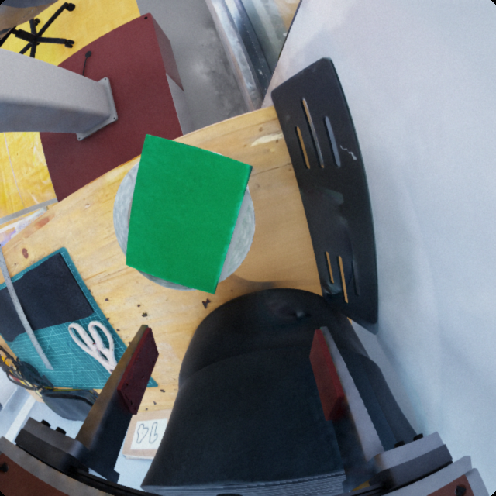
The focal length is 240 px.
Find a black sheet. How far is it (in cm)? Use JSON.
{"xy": [50, 301], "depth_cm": 30.4}
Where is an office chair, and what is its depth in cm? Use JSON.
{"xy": [68, 44], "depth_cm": 65.9}
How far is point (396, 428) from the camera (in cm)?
12.7
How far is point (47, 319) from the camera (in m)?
0.320
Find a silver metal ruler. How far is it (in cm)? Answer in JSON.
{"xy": [12, 292], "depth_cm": 29.8}
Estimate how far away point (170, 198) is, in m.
0.155
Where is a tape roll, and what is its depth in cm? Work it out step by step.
Position in the image: (243, 227)
Endpoints: (233, 233), (253, 239)
Size in pixels = sqrt((253 - 233)^2 + (239 - 233)^2) = 21 px
Actual size ≈ 1.5 cm
Depth = focal length * actual size / size in pixels = 240 * 1.5 / 21 = 17.1 cm
